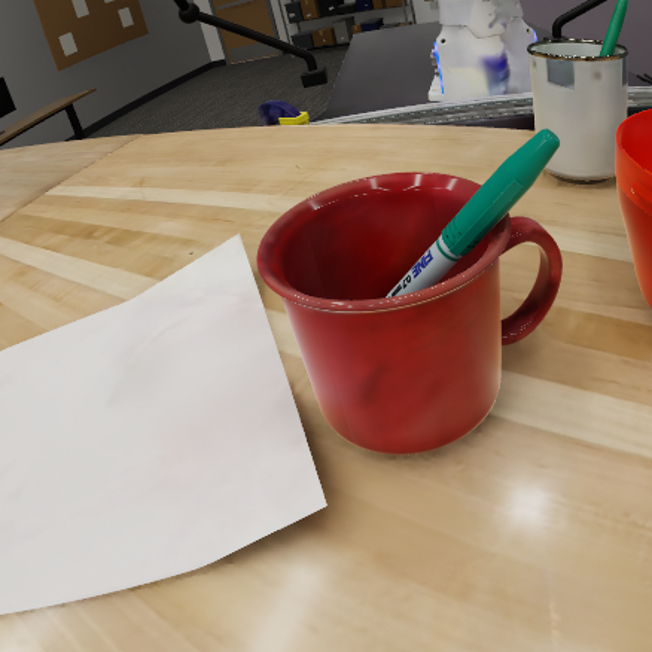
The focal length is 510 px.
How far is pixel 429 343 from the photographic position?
0.511 feet

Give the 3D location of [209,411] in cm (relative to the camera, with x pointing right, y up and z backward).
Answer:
(-5.5, -4.1, -23.7)

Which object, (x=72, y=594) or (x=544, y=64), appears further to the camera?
(x=544, y=64)

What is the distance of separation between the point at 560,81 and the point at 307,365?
25.5 centimetres

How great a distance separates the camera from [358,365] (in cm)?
16.4

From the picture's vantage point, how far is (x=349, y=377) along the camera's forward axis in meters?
0.17

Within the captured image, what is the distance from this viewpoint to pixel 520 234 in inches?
6.83

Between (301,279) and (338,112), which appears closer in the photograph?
(301,279)

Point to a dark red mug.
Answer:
(413, 374)

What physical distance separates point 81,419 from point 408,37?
1345mm

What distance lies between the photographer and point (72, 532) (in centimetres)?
19.4

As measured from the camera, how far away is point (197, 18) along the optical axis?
0.84 metres

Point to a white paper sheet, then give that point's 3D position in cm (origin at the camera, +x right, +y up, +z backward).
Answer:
(200, 448), at (-5.6, -5.5, -21.9)

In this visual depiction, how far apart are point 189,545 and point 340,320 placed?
10.6 cm

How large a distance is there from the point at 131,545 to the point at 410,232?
0.17m

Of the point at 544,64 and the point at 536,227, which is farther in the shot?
the point at 544,64

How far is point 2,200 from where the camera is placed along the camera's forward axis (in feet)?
2.36

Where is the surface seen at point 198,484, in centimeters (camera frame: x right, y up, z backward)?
(-5.3, -6.6, -20.2)

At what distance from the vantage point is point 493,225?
156 millimetres
